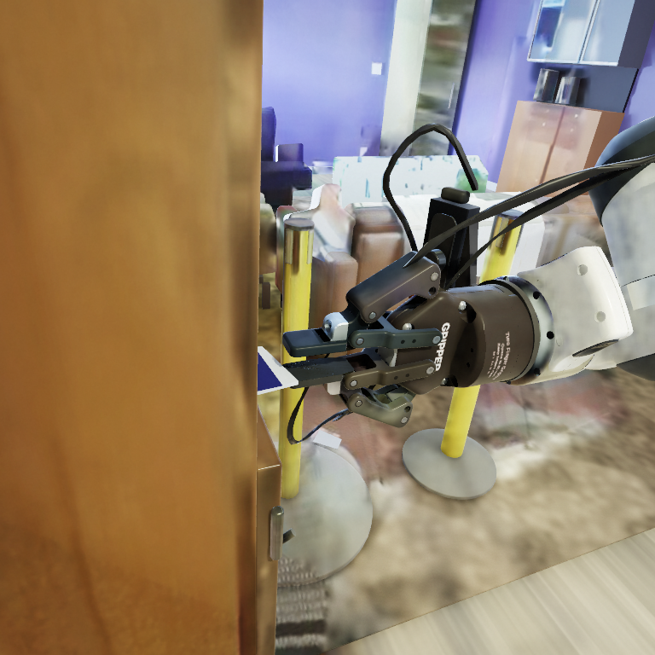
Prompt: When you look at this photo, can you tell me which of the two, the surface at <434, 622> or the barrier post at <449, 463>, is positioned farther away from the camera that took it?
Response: barrier post at <449, 463>

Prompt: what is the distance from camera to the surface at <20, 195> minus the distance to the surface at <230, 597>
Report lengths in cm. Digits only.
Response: -14.5

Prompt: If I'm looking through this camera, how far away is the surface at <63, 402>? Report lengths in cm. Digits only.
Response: 20.0

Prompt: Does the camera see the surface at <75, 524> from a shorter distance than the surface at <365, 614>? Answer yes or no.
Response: yes

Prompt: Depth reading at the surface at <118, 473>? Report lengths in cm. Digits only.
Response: 22.7

